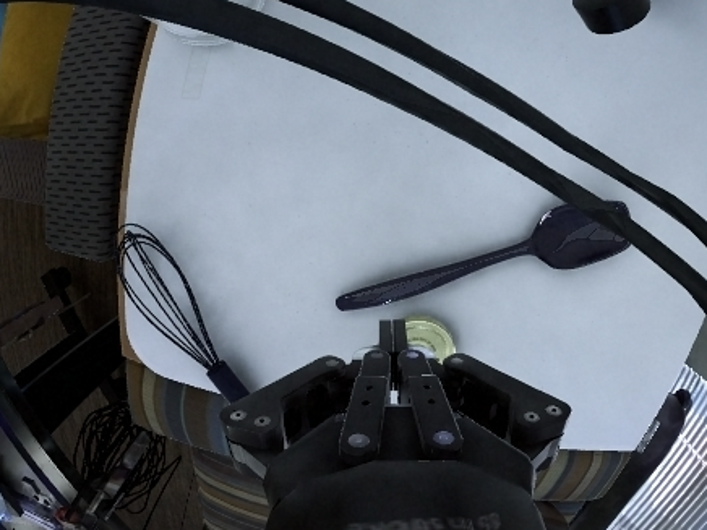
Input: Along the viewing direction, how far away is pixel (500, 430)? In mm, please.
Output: about 131 millimeters
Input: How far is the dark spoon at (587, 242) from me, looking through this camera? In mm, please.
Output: about 270 millimeters
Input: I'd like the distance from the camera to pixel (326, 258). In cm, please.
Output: about 29.8 centimeters
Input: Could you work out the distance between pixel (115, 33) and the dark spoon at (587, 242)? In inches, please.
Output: about 20.0 inches
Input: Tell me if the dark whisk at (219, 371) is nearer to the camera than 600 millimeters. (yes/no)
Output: yes
